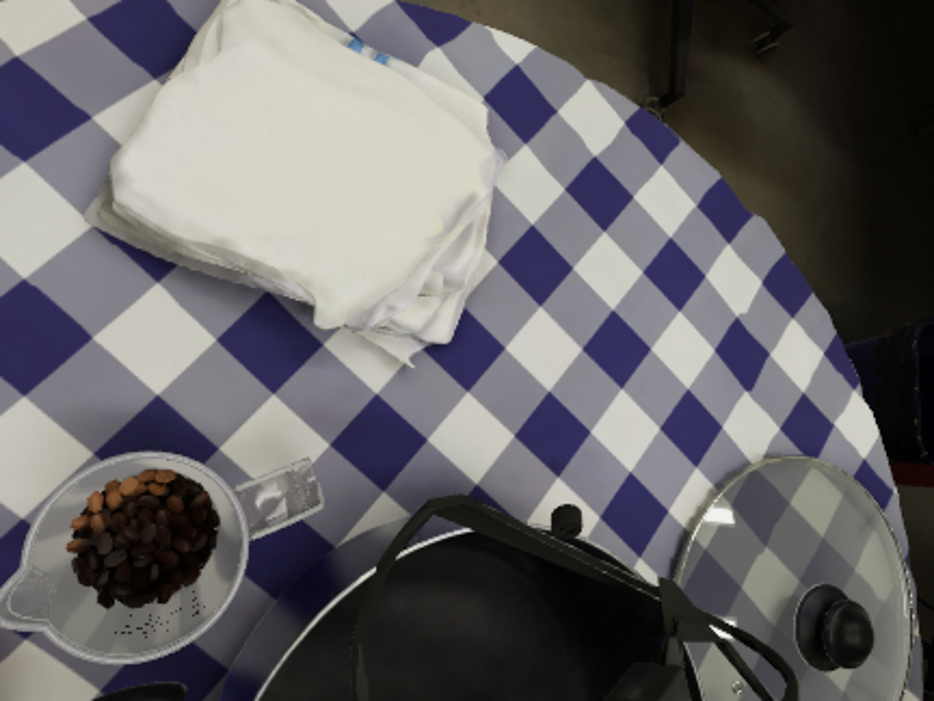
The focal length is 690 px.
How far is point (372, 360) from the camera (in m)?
0.428
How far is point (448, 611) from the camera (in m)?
0.420
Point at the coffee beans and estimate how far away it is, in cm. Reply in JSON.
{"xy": [156, 511], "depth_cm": 33.5}
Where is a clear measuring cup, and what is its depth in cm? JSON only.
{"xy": [59, 591], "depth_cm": 29.7}
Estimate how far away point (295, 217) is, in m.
0.378
